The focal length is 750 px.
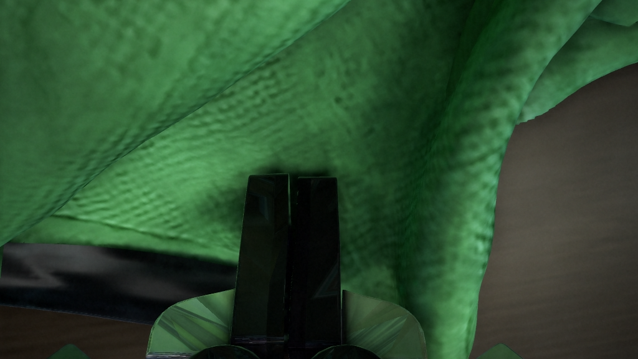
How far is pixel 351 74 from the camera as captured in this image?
4.71 inches

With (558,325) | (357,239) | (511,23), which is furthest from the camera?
(558,325)

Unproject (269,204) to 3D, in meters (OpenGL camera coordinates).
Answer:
(-0.008, -0.004, -0.120)

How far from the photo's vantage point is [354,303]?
0.109 meters

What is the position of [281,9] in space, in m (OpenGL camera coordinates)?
(-0.004, 0.019, -0.082)

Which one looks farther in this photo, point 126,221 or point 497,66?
point 126,221

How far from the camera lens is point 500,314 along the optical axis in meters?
0.159

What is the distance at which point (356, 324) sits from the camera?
0.106 meters

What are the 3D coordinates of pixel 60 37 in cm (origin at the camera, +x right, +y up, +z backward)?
(-3.0, 1.6, -8.6)

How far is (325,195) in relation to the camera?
123 millimetres

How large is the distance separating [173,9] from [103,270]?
7.3 cm

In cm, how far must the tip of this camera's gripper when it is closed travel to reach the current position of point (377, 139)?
2.1

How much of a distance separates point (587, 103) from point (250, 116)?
0.057m

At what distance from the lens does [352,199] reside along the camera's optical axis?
5.26 inches

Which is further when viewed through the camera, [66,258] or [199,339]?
[66,258]

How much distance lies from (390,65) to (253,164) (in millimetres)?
30

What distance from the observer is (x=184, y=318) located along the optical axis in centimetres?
10.6

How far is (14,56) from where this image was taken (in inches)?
3.47

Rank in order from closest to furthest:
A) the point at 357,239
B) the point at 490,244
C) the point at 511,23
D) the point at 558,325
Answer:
the point at 511,23, the point at 490,244, the point at 357,239, the point at 558,325

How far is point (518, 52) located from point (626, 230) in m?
0.073

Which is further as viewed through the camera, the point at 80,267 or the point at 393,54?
the point at 80,267

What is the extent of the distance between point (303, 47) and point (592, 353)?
0.332 ft

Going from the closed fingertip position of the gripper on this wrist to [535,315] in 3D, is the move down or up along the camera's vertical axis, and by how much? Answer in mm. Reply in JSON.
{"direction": "down", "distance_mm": 22}

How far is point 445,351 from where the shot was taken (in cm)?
11.5

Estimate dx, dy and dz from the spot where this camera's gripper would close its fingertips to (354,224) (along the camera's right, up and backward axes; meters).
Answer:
(0.010, -0.001, 0.000)

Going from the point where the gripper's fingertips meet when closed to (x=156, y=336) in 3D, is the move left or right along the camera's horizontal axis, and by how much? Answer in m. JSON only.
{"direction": "left", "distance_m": 0.018}
